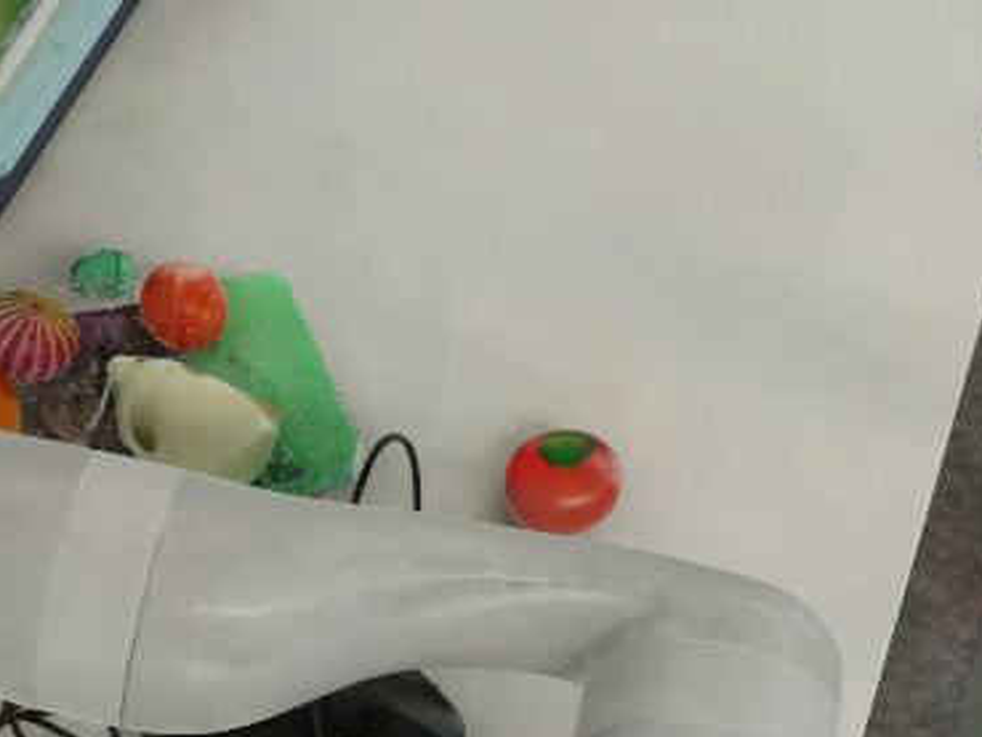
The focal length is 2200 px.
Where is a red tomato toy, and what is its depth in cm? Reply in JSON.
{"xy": [549, 501], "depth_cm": 111.9}
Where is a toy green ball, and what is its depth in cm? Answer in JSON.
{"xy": [115, 288], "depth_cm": 114.5}
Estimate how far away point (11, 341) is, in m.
1.114
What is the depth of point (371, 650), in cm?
74.9
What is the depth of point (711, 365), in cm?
122.1
